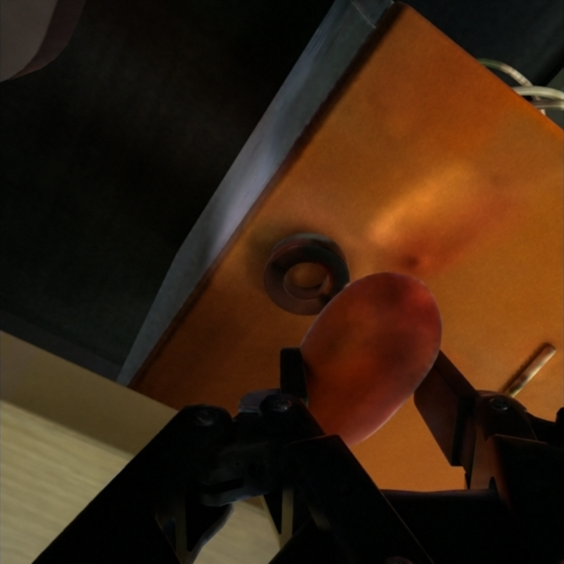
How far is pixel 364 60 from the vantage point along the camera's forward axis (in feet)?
0.999

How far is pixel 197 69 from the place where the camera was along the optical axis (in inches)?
32.36

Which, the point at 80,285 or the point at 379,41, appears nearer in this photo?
the point at 379,41

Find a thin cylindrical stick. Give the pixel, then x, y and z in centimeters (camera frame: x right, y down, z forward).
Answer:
[546, 351], at (22.5, 5.9, 41.4)

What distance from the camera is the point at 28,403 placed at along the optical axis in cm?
16.9

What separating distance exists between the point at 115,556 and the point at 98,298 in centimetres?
109.8

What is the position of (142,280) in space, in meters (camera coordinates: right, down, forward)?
(-0.305, -0.004, 1.068)

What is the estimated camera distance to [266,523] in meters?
0.194

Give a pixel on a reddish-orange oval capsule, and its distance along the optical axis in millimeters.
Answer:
(389,321), 132 millimeters

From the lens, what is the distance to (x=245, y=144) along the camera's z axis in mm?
844

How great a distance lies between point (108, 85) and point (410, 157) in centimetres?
69.1

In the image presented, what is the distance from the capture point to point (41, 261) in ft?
3.468

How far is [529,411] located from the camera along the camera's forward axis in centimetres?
46.2

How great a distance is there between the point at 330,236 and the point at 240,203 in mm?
138

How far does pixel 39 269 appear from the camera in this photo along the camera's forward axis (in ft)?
3.504

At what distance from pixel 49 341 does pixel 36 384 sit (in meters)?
1.084

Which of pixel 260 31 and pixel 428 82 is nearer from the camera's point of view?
pixel 428 82

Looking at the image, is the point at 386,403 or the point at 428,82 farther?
the point at 428,82

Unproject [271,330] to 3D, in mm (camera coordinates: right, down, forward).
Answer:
(-9, 42, 426)
